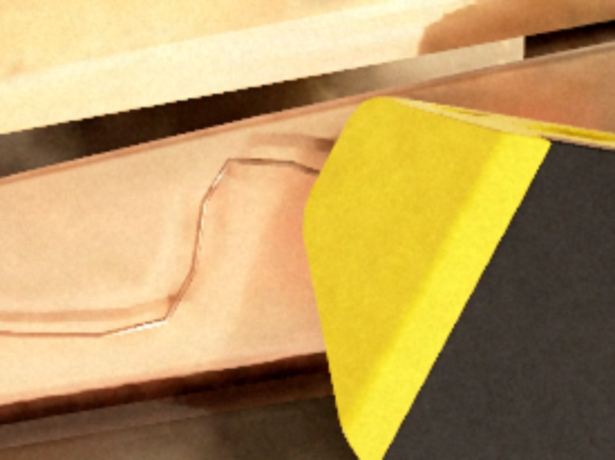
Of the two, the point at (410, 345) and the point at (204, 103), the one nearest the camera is the point at (410, 345).
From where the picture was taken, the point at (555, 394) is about 417 millimeters away.
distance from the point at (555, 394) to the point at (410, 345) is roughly 15 millimeters
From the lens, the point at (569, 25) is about 453 millimeters away.
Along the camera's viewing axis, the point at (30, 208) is 479 millimeters out.
